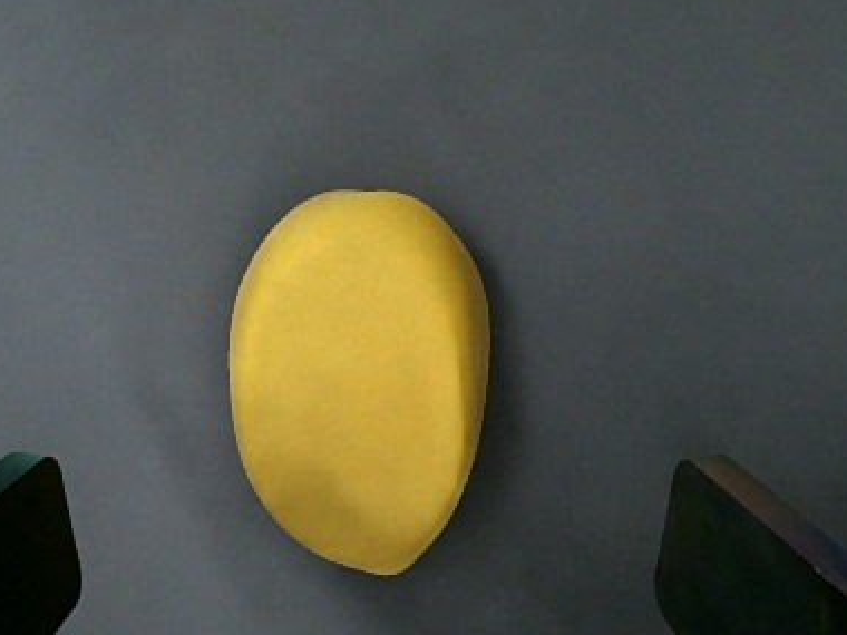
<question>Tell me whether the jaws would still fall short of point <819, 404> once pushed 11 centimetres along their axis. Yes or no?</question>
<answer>no</answer>
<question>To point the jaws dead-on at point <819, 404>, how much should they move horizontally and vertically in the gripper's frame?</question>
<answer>right by 13.3 centimetres, down by 1.8 centimetres</answer>
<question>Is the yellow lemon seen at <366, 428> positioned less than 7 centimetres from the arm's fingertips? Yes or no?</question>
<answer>yes</answer>
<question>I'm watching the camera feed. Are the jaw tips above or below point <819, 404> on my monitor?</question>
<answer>below</answer>
